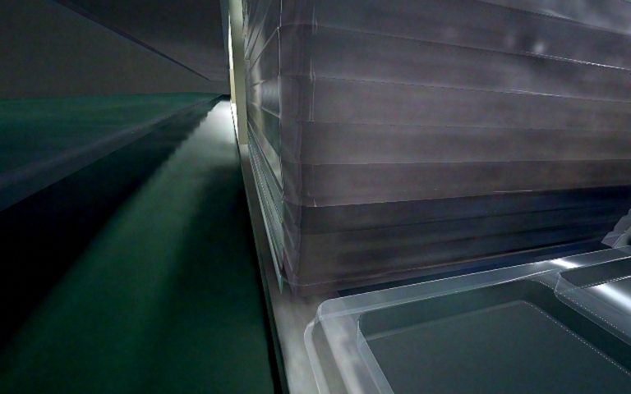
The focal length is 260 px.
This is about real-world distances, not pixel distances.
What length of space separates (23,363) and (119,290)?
0.059m

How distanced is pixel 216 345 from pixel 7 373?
106 mm

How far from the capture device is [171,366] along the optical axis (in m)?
0.146

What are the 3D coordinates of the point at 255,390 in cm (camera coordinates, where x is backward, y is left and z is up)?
(-13.7, 3.2, -10.3)

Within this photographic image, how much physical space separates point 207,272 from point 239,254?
0.035m

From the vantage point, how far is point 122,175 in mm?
448

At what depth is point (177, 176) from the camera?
0.457m

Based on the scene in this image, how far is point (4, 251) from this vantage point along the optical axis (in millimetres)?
234

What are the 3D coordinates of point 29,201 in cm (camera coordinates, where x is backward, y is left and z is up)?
(-33.2, 37.0, -0.6)

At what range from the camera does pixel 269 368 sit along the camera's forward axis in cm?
14.8

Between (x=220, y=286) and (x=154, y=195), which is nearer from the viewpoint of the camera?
(x=220, y=286)

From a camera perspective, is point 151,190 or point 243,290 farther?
point 151,190

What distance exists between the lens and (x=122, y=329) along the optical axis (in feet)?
0.546

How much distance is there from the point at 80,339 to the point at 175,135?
32.32 inches

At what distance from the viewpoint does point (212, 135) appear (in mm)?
881

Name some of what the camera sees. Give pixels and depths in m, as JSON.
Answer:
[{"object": "stacked tray", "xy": [366, 177], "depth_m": 0.130}]

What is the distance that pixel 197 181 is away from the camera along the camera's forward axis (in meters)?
0.438

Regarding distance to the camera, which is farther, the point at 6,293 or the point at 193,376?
the point at 6,293
